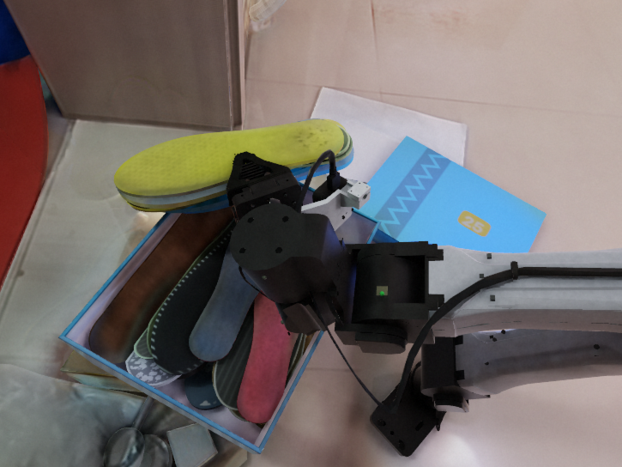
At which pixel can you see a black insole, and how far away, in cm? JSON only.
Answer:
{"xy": [179, 306], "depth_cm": 50.0}

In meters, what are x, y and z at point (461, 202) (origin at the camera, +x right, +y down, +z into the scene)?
(0.271, -0.057, 0.783)

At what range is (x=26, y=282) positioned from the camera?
649mm

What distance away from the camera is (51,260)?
0.670m

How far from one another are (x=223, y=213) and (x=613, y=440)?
65.1 cm

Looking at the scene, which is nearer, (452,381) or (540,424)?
(452,381)

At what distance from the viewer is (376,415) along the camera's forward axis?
59.0 centimetres

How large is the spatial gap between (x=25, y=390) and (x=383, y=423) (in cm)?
46.4

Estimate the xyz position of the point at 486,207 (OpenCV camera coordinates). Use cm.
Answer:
(31.7, -4.7, 78.4)

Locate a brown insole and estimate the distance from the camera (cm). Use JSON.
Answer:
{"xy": [125, 332], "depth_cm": 47.8}

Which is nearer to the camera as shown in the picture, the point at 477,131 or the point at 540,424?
the point at 540,424

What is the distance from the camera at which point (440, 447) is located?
0.603 metres

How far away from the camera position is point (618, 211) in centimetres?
85.6

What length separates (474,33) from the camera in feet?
3.584

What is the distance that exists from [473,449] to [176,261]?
48.0cm

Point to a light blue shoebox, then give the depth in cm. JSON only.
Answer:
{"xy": [222, 422], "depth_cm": 50.2}

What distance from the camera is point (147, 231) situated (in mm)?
714

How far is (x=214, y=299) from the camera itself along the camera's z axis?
0.506 m

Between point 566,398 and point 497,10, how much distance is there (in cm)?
98.8

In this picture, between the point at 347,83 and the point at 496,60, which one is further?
the point at 496,60
